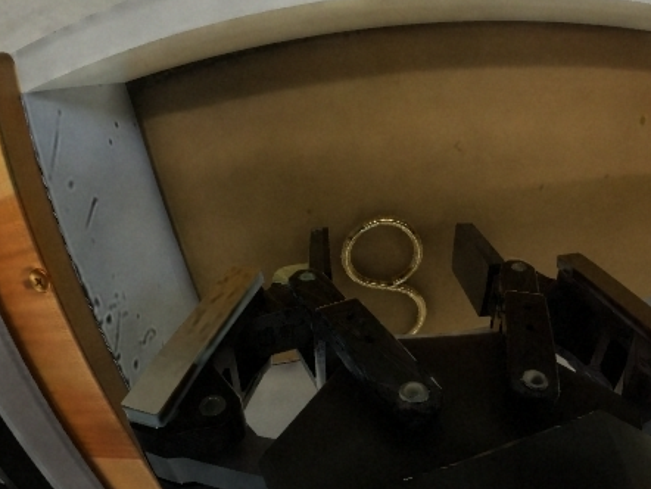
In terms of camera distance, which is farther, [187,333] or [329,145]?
[329,145]

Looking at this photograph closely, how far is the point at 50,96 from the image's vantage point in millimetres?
98

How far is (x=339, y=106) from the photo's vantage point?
0.156m

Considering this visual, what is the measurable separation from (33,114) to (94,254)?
0.150 feet

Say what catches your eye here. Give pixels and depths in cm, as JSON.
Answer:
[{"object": "curved brass rod", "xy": [393, 221], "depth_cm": 17.7}]

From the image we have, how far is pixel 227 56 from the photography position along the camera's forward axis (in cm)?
14.3

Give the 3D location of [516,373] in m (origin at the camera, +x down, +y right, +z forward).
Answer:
(0.025, 0.039, 0.077)

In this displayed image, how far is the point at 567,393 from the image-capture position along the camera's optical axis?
7.8 centimetres

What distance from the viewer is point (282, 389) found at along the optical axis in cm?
20.3

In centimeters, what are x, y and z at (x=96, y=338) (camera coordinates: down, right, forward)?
(2.6, -6.6, 10.8)

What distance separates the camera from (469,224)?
0.163 m

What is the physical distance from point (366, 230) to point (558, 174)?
0.302 ft

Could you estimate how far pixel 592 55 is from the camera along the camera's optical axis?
0.140m

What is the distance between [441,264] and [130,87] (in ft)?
0.503

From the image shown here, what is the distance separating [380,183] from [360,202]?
0.039ft

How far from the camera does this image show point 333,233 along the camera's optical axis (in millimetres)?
183

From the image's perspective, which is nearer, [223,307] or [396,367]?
[396,367]

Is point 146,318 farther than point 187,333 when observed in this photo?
Yes
